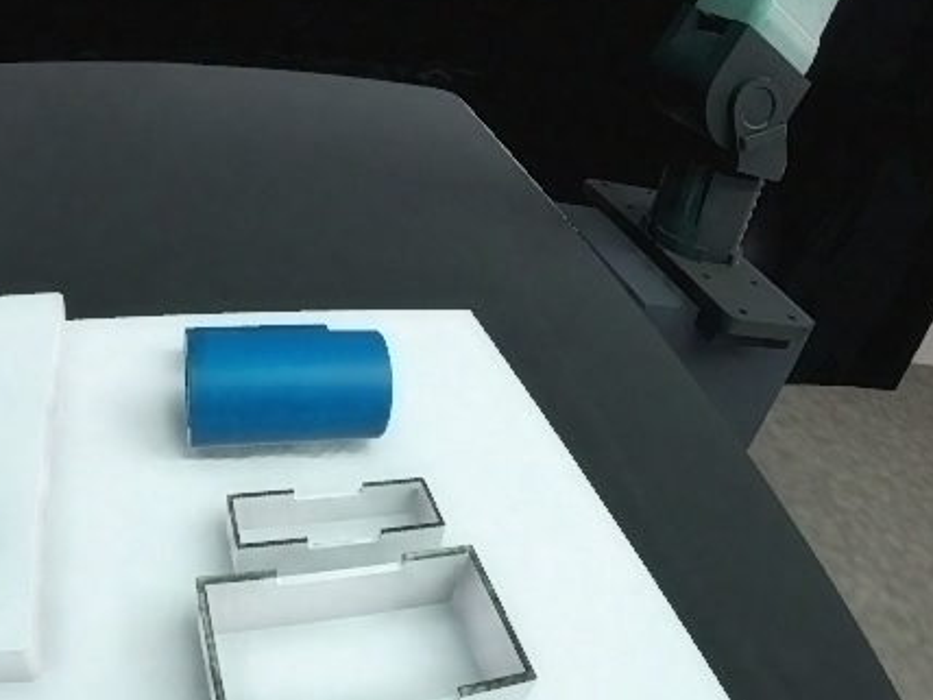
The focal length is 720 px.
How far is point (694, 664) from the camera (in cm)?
17.9
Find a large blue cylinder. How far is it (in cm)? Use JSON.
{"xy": [251, 397], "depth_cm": 19.3}
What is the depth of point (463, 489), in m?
0.22
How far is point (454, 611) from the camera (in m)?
0.18
